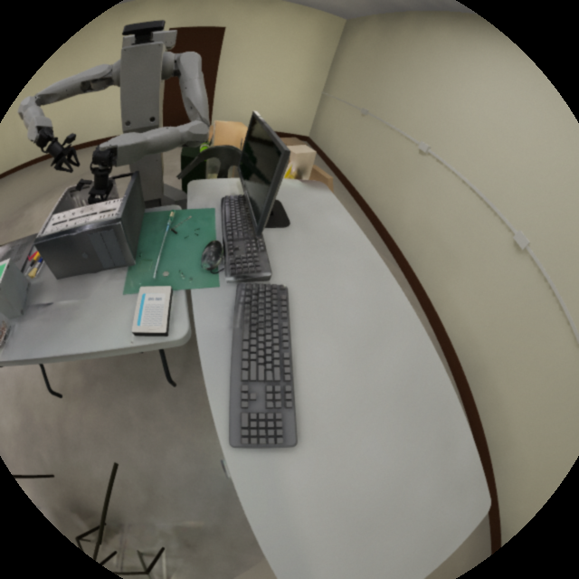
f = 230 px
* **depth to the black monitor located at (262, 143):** 63.8cm
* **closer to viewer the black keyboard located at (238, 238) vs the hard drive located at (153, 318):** the hard drive
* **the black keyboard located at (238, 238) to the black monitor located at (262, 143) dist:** 33.4cm
